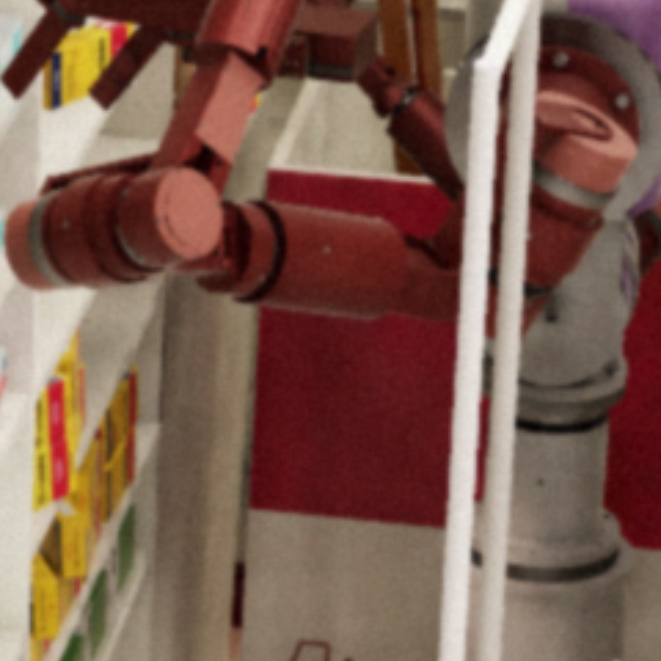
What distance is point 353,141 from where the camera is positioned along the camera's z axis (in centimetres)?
479.5

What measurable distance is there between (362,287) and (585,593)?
63.7 cm

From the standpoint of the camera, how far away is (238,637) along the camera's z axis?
5.209 metres

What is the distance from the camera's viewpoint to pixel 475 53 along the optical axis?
11.087 feet

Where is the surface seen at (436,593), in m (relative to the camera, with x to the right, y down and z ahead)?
(0.112, 0.278, 4.601)

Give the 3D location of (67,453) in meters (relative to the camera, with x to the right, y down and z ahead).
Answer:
(-0.223, 0.104, 3.701)

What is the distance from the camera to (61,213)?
2.951m

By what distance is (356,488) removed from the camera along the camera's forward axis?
456.7cm

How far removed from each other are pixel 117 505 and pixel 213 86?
116.0cm

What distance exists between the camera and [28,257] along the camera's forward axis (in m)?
2.985

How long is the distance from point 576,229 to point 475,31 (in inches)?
12.67

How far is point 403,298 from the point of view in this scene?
10.330 ft

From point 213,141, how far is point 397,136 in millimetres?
1182

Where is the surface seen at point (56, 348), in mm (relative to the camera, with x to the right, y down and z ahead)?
(-229, 15, 3643)

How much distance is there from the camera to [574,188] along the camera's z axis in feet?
10.331

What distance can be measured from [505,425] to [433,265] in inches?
5.26

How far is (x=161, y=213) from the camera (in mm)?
2897
